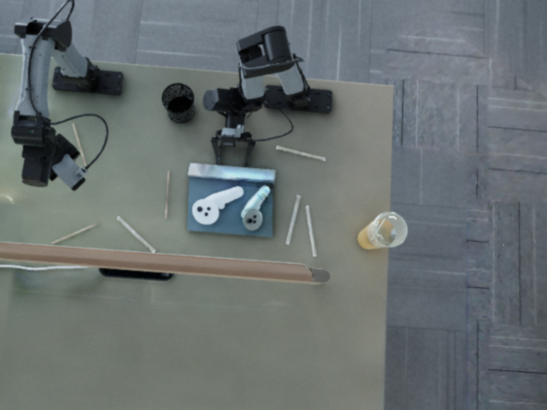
If I drew a straight line from the black mesh cup at (175, 106) to the spot at (285, 189), how long would it be?
a: 0.85m
b: 0.40m
Answer:
b: 0.40m
If I drew a straight line from the reddish-brown desk divider at (268, 270) to the spot at (259, 14), how long would it be?
a: 1.53m
b: 0.86m
Answer:
a: 1.53m
If I drew a straight line from the pale blue handheld controller at (251, 217) to the spot at (302, 211), how long would it be?
a: 0.16m
b: 0.10m
Answer:
a: 0.16m
If I drew a straight line from the spot at (53, 190) to the spot at (447, 184), how long would it be?
a: 0.33m
b: 0.73m
c: 1.59m
Answer:
c: 1.59m
If I drew a straight line from the spot at (129, 308) to the spot at (114, 283), how long would it be?
a: 0.08m
b: 0.03m
c: 0.05m
d: 0.15m
Answer:
a: 0.08m
